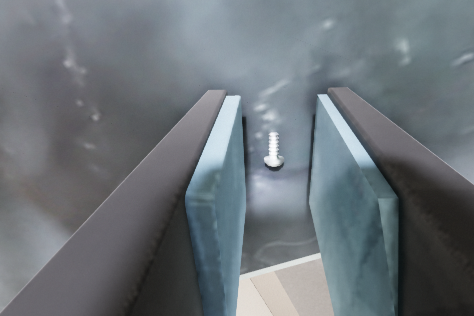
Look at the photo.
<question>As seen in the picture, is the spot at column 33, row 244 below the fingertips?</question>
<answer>yes</answer>
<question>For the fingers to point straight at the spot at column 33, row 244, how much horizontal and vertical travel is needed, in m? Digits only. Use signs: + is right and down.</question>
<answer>-0.078, 0.038</answer>
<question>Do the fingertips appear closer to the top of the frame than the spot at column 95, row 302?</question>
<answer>yes</answer>
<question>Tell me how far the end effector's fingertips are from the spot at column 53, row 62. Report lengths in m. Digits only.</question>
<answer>0.056</answer>
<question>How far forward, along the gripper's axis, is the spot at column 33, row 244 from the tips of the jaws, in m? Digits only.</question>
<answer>0.008</answer>
